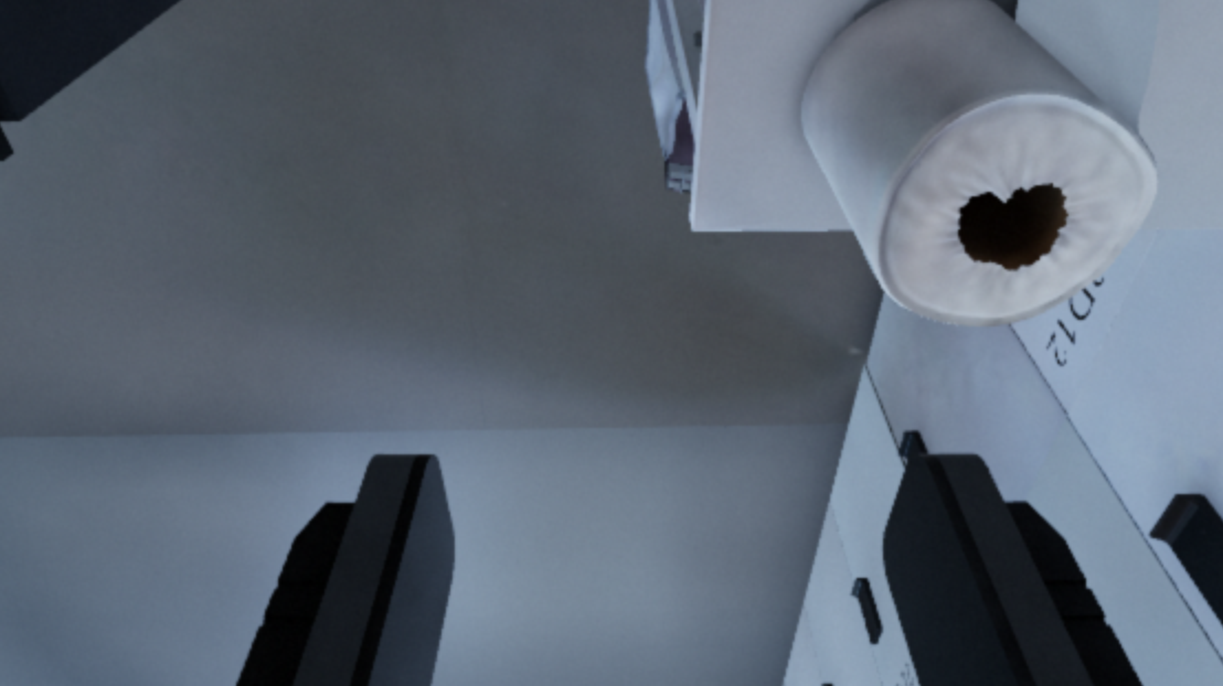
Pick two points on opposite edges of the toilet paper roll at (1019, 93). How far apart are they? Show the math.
Actual size ≈ 12.8 cm
Edge pixels: (804, 93), (1145, 93)
Size in the image = 1145 - 804 = 341 px
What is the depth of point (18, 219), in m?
1.250
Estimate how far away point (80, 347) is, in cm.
141.5
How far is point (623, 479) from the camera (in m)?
1.669
